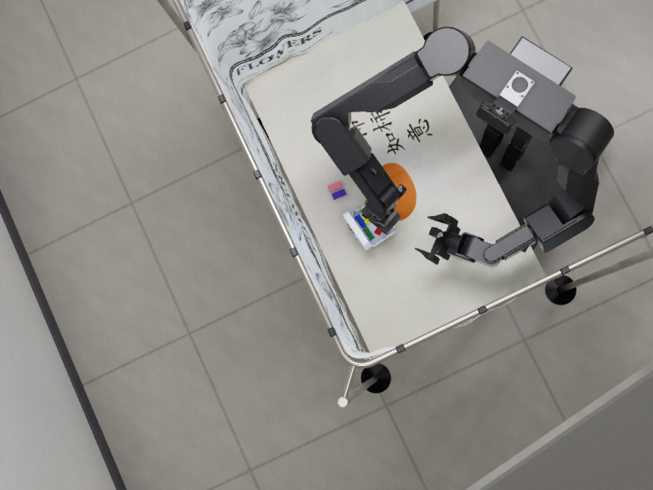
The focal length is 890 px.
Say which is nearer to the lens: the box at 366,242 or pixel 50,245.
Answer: box at 366,242
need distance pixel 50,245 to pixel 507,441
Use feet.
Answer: 7
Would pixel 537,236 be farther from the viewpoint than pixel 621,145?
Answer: no
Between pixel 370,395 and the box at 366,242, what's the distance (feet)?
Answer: 3
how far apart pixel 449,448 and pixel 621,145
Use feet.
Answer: 5
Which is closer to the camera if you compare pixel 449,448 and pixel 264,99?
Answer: pixel 264,99
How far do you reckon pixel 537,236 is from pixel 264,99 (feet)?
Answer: 3
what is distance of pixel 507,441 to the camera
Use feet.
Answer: 11
